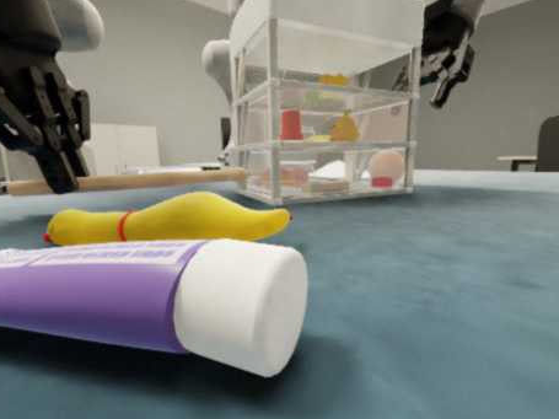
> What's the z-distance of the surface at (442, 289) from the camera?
11.0cm
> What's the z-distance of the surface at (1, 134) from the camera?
23.6cm
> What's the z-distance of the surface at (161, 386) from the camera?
6.7cm
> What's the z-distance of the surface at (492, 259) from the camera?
14.0cm
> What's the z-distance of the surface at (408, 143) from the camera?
38.4cm
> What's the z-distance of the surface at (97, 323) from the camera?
6.7cm
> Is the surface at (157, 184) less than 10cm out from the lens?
No
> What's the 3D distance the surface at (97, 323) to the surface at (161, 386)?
2.1cm
